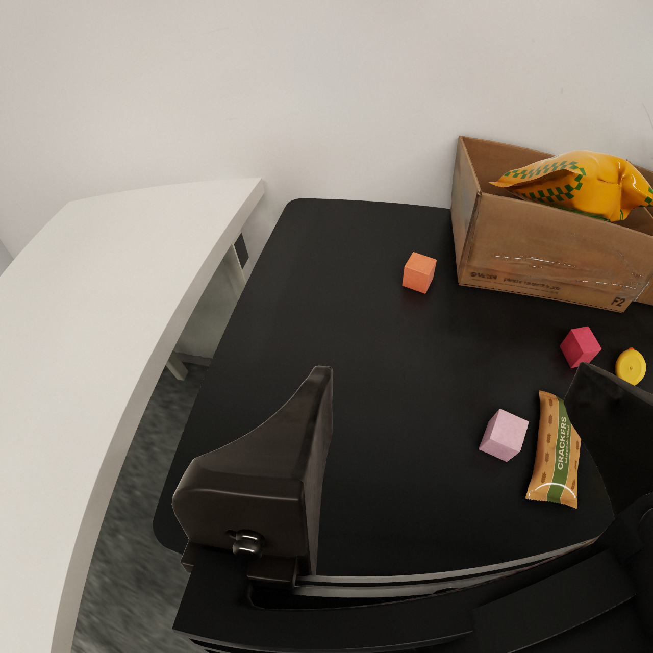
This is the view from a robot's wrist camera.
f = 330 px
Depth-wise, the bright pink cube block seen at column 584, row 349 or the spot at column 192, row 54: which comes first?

The bright pink cube block seen at column 584, row 349 is closer.

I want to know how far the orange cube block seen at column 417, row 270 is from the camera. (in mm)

Estimated at 413 mm.

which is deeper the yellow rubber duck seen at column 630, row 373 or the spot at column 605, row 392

The yellow rubber duck seen at column 630, row 373 is deeper.

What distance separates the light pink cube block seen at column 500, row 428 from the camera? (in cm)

About 27.7 cm from the camera.

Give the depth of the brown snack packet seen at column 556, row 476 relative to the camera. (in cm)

It's roughly 25.0 cm from the lens.

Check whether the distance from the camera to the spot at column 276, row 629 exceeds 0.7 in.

yes

